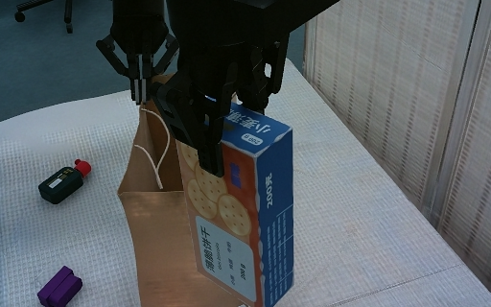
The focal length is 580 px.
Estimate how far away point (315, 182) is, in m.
1.102
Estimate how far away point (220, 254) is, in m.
0.553
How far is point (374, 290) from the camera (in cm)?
90.4
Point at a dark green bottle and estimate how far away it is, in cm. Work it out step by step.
Location: (58, 180)
Endpoints: (53, 174), (69, 195)
Apparent size = sqrt((69 - 53)**2 + (195 - 174)**2) = 26 px
True size ~ 5.2 cm
Distance = focal length * true size / apparent size = 580 * 5.2 / 26 = 116.0 cm
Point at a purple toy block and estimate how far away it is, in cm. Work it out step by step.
Location: (58, 291)
Endpoints: (49, 281), (70, 300)
Apparent size = sqrt((70 - 49)**2 + (300 - 281)**2) = 28 px
True size ~ 4.4 cm
Distance = focal length * true size / apparent size = 580 * 4.4 / 28 = 91.1 cm
